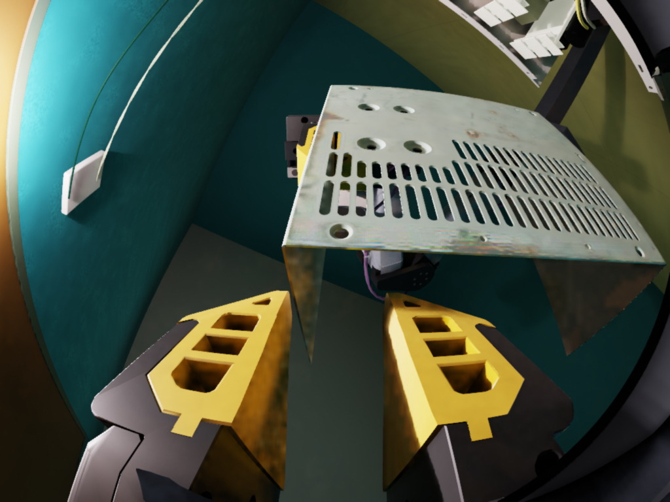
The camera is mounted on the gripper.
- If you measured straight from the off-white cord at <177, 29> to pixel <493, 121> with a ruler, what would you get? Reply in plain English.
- A string stretched from the off-white cord at <177, 29> to pixel <493, 121> would measure 51.4 centimetres.
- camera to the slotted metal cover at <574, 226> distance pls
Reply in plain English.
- The camera's distance to the slotted metal cover at <574, 226> comes out to 12.8 centimetres.
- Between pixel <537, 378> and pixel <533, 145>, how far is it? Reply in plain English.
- Going straight from pixel <533, 145> to pixel <537, 378> covers 12.1 centimetres.
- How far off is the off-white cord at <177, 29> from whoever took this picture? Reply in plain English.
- From the lens, the off-white cord at <177, 29> is about 34.1 centimetres away.
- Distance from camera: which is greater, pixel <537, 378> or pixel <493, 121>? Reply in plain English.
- Of pixel <537, 378> and pixel <493, 121>, the one sitting further away is pixel <493, 121>.
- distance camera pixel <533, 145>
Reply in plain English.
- The z-distance from the camera to pixel <533, 145> is 11.4 centimetres.
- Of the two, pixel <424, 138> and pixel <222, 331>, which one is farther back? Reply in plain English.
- Between pixel <222, 331> and pixel <424, 138>, the one that lies farther from the camera is pixel <424, 138>.
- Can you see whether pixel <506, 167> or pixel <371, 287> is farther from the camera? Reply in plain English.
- Between pixel <506, 167> and pixel <371, 287>, the object deeper in the scene is pixel <371, 287>.
